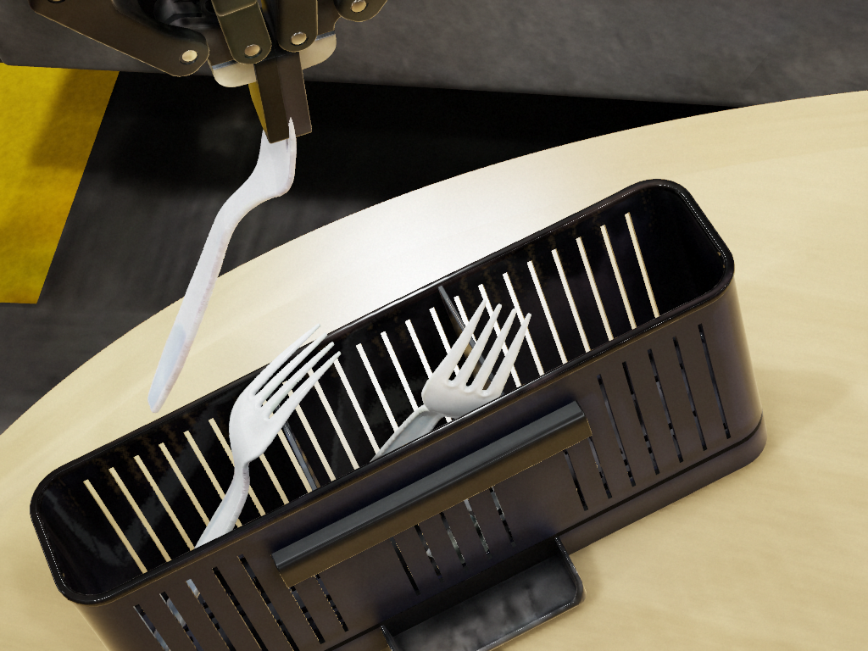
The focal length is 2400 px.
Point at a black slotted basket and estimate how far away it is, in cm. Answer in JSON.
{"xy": [644, 392], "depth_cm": 85.8}
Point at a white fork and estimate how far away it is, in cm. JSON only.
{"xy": [275, 183], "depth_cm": 73.4}
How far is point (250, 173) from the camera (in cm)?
180.3
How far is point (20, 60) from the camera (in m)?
1.69
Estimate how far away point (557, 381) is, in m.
0.83
